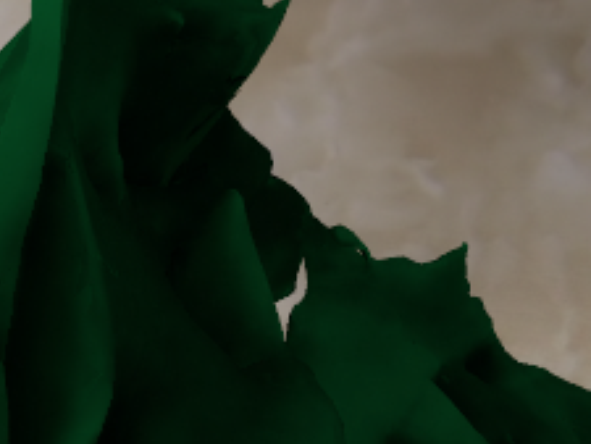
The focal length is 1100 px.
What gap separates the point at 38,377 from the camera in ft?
0.32

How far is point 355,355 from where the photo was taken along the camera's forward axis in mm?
195

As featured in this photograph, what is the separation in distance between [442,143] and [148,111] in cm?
27.3

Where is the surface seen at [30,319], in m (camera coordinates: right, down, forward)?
(-0.024, 0.009, 0.102)

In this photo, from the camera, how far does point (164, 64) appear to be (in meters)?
0.15

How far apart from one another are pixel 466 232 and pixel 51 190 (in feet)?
1.03

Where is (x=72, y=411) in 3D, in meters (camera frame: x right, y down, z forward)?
(-0.019, 0.016, 0.096)

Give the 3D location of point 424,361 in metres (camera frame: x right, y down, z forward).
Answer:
(0.024, 0.025, 0.203)

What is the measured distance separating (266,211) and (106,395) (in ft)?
0.56

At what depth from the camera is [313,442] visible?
10.5 centimetres

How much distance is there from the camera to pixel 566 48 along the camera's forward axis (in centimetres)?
41.4

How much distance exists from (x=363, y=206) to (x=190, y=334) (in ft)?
0.96

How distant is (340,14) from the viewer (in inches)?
16.72

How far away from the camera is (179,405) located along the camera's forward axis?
10.9 centimetres

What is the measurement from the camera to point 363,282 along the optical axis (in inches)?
8.42

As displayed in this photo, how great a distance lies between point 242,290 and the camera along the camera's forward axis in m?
0.14
